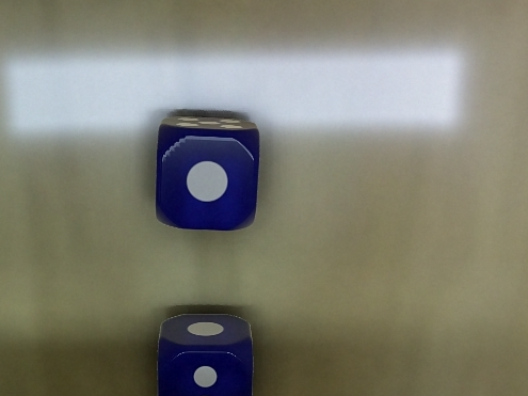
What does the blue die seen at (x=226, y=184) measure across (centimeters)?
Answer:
1.2 cm
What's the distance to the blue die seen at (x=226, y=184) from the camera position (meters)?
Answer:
0.092 m
